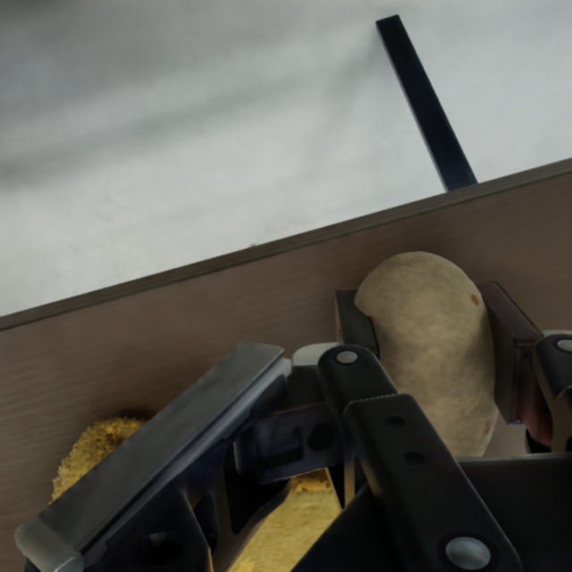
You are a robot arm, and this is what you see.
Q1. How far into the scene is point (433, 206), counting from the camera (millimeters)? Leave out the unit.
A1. 186

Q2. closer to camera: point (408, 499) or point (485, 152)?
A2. point (408, 499)

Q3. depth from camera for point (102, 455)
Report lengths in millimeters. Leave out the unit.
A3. 182

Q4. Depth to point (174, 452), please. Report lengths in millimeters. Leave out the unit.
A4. 91

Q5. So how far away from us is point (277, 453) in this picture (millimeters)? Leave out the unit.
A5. 119

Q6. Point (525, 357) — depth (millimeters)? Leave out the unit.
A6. 131

